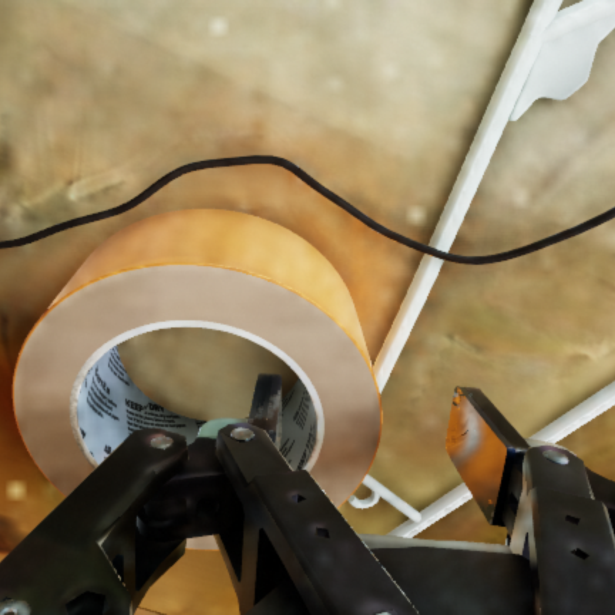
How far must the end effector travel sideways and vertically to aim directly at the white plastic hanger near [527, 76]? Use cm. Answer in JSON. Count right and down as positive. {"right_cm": 4.6, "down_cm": -9.7}
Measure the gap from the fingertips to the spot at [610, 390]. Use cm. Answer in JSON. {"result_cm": 11.4}
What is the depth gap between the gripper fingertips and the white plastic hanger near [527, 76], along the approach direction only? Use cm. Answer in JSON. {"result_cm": 2.0}
